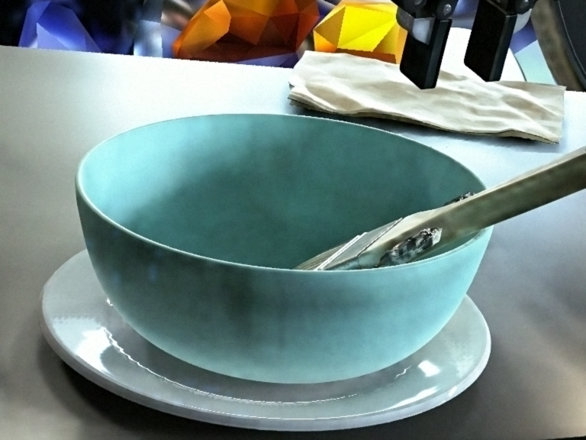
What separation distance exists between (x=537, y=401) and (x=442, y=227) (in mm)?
87

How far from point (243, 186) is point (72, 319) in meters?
0.116

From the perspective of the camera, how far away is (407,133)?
0.984 m

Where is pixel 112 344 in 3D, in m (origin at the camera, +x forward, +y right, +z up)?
(0.706, -0.074, -0.051)

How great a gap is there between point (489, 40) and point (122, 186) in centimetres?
20.5

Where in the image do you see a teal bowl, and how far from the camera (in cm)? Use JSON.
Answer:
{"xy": [189, 246], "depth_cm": 77.1}

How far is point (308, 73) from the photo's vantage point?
104.9cm

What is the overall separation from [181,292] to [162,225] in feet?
0.412

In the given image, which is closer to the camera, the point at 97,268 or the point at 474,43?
the point at 97,268

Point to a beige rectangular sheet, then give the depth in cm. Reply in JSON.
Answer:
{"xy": [344, 95], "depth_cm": 101.2}

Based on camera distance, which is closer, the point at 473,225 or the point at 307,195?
the point at 473,225

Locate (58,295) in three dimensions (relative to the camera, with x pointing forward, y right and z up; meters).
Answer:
(0.725, -0.098, -0.031)

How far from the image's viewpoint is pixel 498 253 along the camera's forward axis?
84.0 centimetres

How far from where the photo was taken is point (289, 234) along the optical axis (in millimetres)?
786

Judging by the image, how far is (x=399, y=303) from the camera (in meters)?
0.649

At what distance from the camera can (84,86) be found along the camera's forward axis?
1007 mm

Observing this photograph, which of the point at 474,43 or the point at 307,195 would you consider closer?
the point at 307,195

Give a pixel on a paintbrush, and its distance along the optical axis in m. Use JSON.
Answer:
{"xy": [568, 177], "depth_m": 0.644}

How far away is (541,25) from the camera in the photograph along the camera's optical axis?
1597mm

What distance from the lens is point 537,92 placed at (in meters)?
1.065
